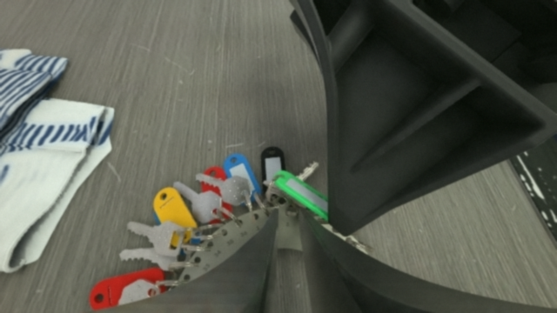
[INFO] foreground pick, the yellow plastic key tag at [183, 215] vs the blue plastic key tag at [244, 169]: the yellow plastic key tag
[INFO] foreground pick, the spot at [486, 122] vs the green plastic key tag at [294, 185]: the spot at [486, 122]
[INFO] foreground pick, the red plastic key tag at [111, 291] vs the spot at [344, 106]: the spot at [344, 106]
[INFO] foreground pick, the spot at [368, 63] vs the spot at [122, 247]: the spot at [368, 63]
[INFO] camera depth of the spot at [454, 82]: 5.8cm
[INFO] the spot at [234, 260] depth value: 5.4cm
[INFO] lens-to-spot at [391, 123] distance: 7.3cm
